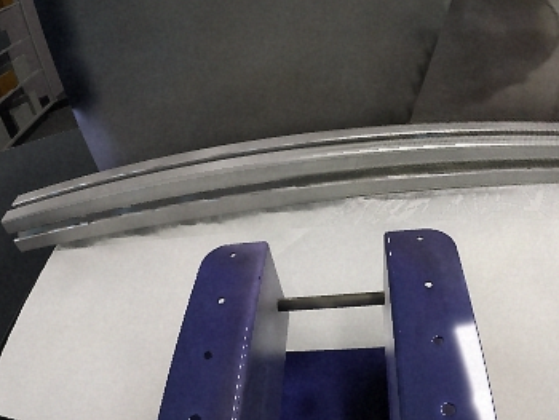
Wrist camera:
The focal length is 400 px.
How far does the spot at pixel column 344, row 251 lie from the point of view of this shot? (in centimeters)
25.1 cm
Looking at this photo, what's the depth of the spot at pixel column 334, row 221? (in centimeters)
27.8 cm
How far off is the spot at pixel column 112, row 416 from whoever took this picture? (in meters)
0.189 m
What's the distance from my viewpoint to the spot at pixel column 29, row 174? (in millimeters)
644 mm
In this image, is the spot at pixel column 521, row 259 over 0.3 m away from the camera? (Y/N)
N
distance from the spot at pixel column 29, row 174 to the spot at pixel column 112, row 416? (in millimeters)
612 mm
